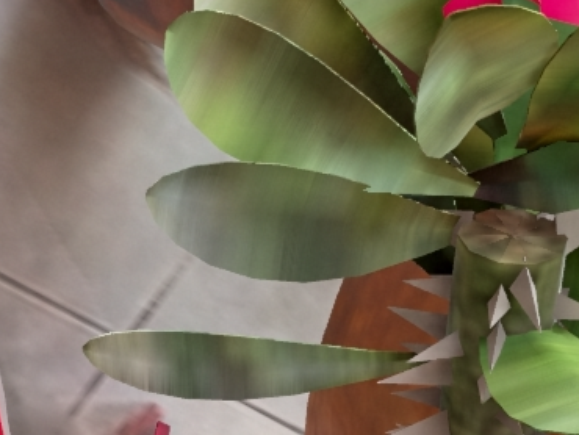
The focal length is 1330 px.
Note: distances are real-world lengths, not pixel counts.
Input: distance between pixel (168, 249) and pixel (376, 100)? Reply in plain English.
Output: Estimated: 91.9 centimetres.
Input: More than 8 centimetres between the camera and pixel (504, 287)?
Output: Yes
Input: the depth at pixel (168, 249)? Reply in plain English.
Output: Estimated at 109.5 centimetres.
Input: Looking at this photo, what's the depth of pixel (376, 100)? Reply in plain English.
Output: 18.4 centimetres.
Input: Tell me the distance from the viewpoint to pixel (91, 69). Reply in plain English.
Output: Looks like 101.8 centimetres.
Input: Pixel (288, 132) is less than 34 centimetres from camera, true?
Output: Yes
Input: What's the range from the camera to pixel (323, 111)? Reply in plain English.
Output: That's 16.1 centimetres.
Input: Pixel (514, 8) — depth? Reply in plain English.
Output: 14.1 centimetres or so.
